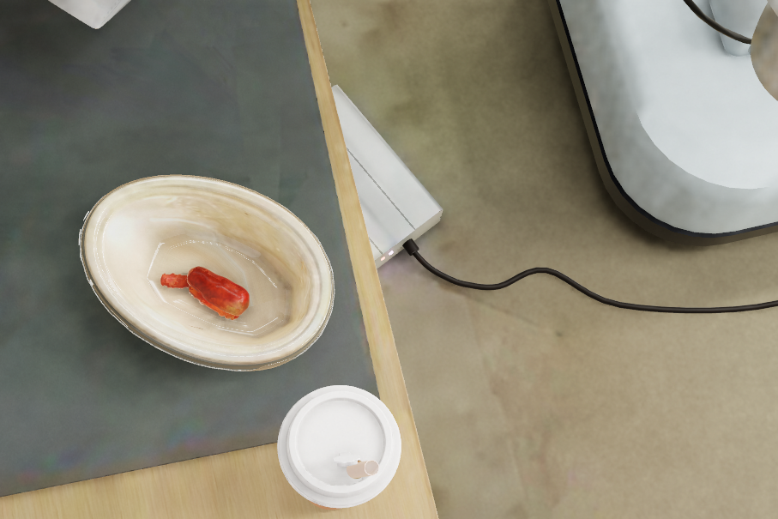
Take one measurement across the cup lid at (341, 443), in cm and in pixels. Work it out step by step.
Actual size ≈ 9.2 cm
Opposite edges: (295, 490), (382, 403)
Size in the image = √((382 − 295)² + (490 − 403)²) = 123 px
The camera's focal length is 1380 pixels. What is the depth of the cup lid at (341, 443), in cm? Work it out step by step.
Depth = focal length × actual size ÷ size in the image = 1380 × 9.2 ÷ 123 = 103.2 cm
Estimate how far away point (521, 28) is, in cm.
213.7
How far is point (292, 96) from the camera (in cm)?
128.5
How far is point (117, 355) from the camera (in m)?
1.212
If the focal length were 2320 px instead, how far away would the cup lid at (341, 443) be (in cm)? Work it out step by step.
Depth = focal length × actual size ÷ size in the image = 2320 × 9.2 ÷ 123 = 173.5 cm
